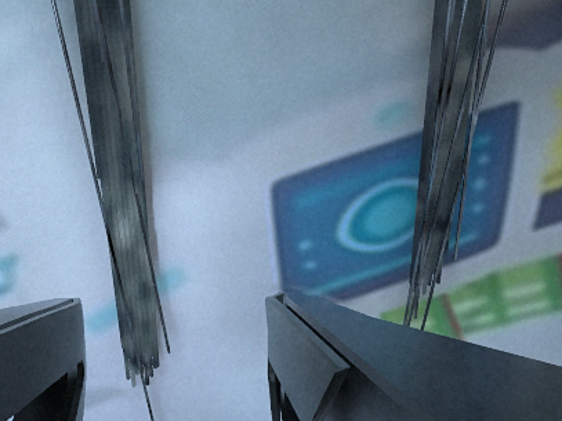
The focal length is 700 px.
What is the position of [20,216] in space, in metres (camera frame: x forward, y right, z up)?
(0.148, -0.056, -0.001)

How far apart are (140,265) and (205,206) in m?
0.020

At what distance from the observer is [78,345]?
97mm

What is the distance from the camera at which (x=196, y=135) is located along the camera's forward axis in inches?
5.69

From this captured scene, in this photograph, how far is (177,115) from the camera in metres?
0.141

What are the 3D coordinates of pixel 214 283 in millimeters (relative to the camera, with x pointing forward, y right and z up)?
(170, -16, -18)

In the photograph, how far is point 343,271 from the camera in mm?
176

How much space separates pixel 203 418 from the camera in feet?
0.656

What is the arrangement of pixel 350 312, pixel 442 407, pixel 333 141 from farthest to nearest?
1. pixel 333 141
2. pixel 350 312
3. pixel 442 407

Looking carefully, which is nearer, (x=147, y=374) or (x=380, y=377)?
(x=380, y=377)

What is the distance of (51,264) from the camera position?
157 millimetres

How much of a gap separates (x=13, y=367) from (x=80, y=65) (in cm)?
7.5

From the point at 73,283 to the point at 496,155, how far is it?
10.2 cm

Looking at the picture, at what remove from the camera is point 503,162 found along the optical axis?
165mm

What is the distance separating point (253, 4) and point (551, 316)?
0.417ft

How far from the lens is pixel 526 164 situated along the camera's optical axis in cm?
16.7

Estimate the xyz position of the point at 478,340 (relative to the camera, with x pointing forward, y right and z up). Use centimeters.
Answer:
(20.2, 5.5, -3.6)

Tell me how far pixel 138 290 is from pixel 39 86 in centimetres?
5.4

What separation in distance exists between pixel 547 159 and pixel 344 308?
0.329ft

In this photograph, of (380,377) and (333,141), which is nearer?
(380,377)

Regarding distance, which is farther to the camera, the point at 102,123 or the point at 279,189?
the point at 279,189

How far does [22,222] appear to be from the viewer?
0.488 ft

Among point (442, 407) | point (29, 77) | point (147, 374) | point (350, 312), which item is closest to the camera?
point (442, 407)
